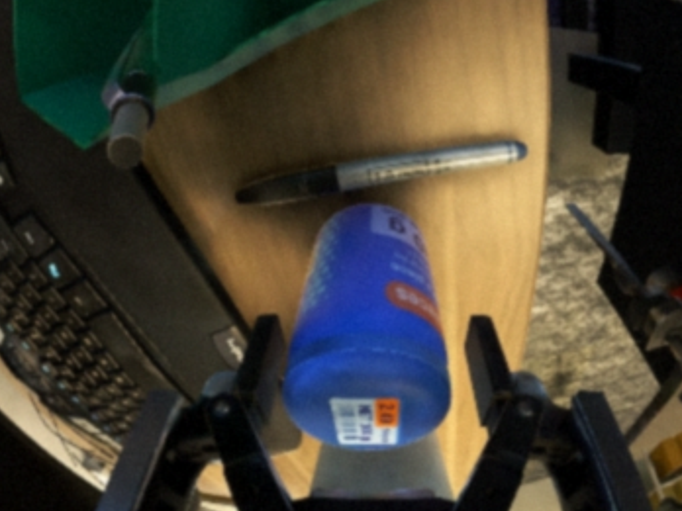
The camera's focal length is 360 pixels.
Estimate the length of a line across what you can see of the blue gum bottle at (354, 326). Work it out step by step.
Physical size ≈ 5.0 cm
Opposite edges: (293, 326), (442, 326)
Size in pixels = 442 - 293 = 149 px
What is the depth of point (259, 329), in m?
0.119
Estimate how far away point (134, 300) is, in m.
0.173
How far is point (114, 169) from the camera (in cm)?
14.2
